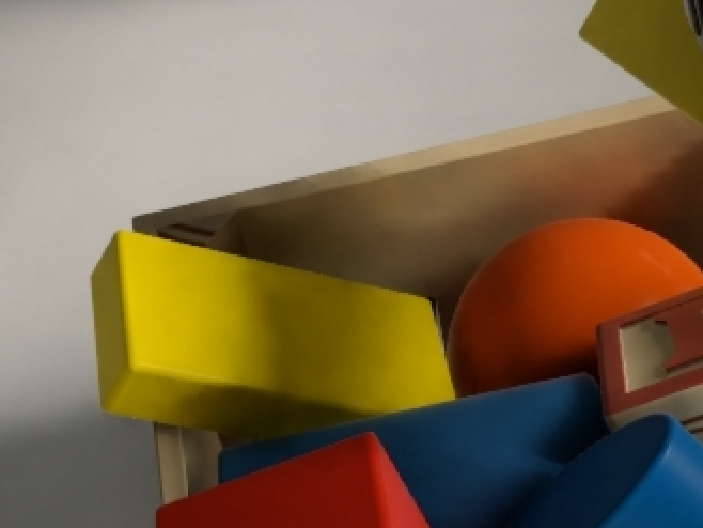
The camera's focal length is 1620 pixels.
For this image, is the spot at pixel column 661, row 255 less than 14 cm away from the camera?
No

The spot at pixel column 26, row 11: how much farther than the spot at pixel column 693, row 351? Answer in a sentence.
I'd say 18.6 cm.

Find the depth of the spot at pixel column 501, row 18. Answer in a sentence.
Its depth is about 39.4 cm.

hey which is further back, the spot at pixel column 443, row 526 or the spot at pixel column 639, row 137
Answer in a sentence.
I'd go with the spot at pixel column 639, row 137.

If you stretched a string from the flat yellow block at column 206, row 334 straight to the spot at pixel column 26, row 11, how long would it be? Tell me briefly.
Approximately 19.8 cm.

